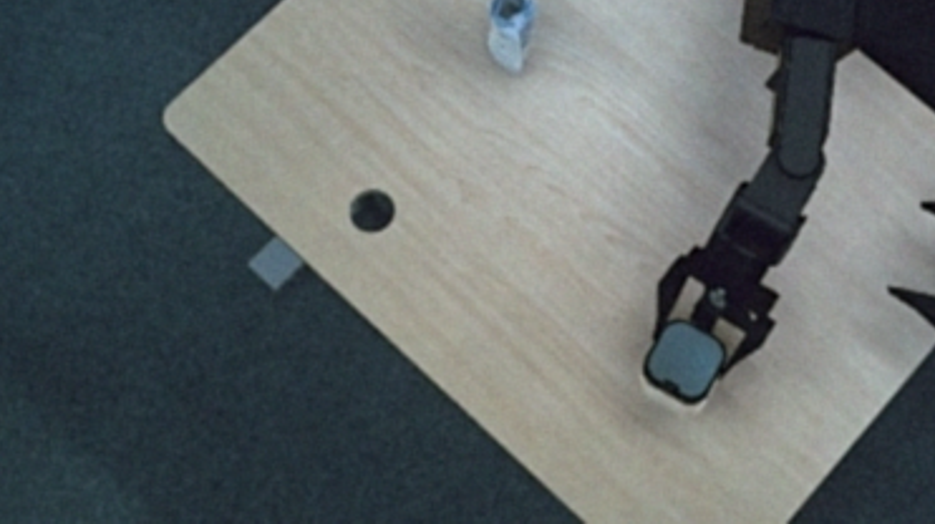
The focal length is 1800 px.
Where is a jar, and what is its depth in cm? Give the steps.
Position in the image: (676, 346)
Edge pixels: (649, 350), (715, 383)
Size in pixels = √((715 − 649)² + (383 − 350)²) = 74 px
Physical size ≈ 7.4 cm
Depth = focal length × physical size ÷ size in pixels = 1800 × 7.4 ÷ 74 = 180.0 cm
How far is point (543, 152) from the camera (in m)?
2.004
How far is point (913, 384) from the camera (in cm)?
255.6
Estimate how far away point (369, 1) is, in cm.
206.5
